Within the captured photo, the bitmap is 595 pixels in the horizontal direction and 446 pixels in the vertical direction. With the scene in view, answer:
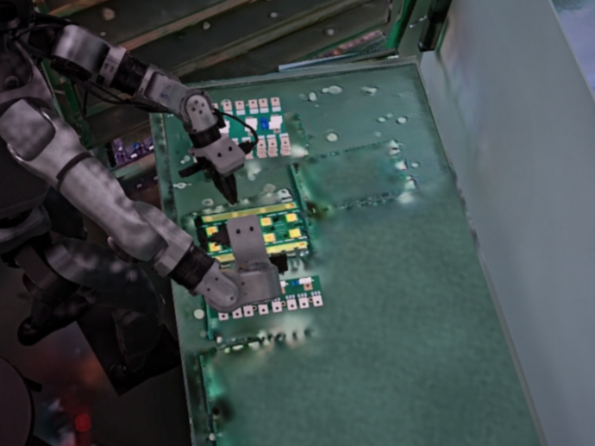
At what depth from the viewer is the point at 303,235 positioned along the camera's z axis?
126.3 cm

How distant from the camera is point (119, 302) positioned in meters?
1.500

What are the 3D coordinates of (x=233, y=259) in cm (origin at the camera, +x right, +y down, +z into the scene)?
(-10.5, 5.9, 123.6)

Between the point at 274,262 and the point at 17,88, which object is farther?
the point at 274,262

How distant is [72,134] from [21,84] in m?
0.104

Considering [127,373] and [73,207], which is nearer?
[73,207]

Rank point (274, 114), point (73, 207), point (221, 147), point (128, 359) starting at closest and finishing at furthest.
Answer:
point (221, 147) → point (274, 114) → point (73, 207) → point (128, 359)

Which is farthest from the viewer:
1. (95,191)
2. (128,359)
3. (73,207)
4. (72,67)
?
(128,359)

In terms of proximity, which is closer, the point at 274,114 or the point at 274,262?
the point at 274,262

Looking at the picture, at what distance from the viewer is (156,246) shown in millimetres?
1003

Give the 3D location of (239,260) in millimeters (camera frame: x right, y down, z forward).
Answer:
(-85, 54, 1104)

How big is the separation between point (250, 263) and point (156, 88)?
0.322 metres

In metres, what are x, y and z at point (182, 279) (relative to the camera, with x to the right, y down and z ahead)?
(-0.153, 0.074, 1.001)

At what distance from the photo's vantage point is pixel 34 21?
110.9 centimetres

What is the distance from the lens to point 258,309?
120.6cm

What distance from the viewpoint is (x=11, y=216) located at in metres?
1.289

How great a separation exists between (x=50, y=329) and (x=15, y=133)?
3.497 feet

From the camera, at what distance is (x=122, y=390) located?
191.8 cm

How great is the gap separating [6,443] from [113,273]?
393 mm

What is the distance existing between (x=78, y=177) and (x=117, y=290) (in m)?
0.506

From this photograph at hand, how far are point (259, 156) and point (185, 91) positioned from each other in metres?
0.210

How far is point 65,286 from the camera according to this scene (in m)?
1.345

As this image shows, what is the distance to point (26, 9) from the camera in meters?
0.971
